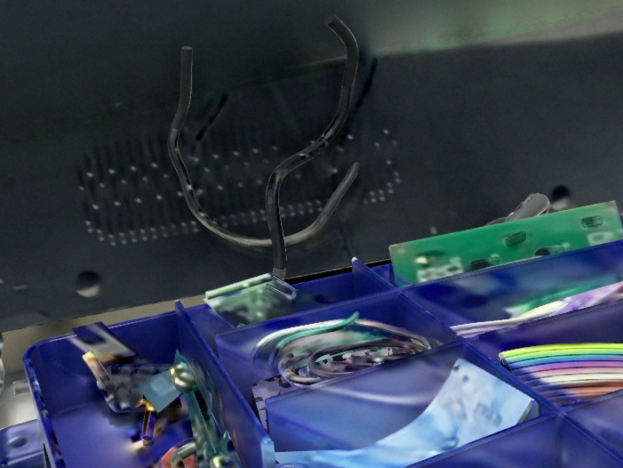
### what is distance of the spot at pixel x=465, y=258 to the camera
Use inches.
roughly 9.5 inches

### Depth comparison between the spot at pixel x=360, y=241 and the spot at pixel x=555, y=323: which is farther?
the spot at pixel x=360, y=241

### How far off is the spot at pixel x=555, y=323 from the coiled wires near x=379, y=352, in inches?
roughly 1.8 inches

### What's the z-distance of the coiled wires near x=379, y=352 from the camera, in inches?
roughly 8.3 inches

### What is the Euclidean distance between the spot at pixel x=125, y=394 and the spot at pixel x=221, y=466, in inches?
roughly 1.9 inches

